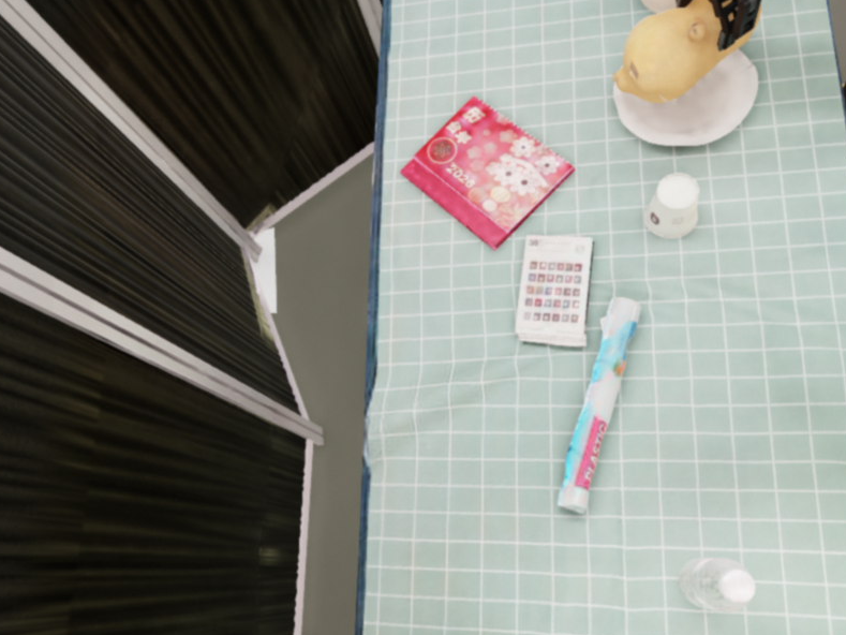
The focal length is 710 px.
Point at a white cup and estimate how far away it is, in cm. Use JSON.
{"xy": [669, 196], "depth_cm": 97.8}
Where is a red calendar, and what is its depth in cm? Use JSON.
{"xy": [488, 156], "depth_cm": 112.2}
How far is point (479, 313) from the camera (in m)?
1.069
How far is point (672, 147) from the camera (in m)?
1.071
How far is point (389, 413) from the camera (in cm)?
104.4
